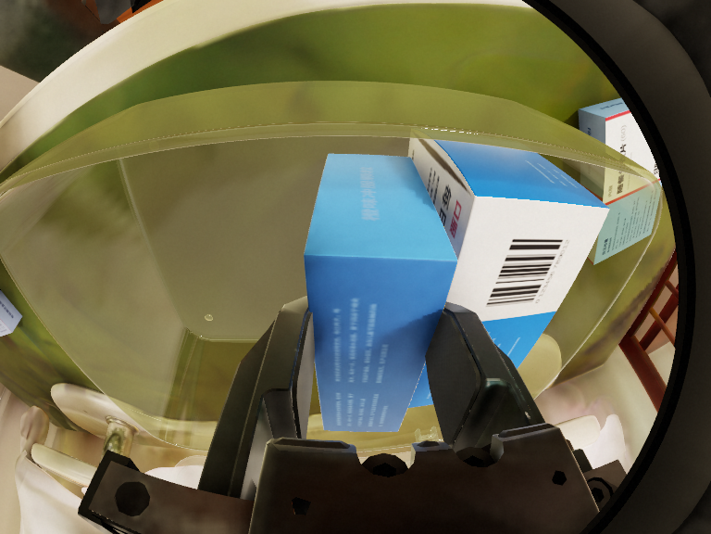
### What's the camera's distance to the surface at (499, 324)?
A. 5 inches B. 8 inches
A

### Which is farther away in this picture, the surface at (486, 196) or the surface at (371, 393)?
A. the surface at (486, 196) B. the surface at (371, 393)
B

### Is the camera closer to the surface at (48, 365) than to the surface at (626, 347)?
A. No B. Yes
B

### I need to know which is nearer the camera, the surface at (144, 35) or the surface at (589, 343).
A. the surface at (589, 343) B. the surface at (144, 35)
B

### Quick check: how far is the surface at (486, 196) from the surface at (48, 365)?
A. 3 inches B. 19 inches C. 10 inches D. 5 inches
B

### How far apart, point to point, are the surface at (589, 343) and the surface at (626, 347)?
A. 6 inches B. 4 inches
A

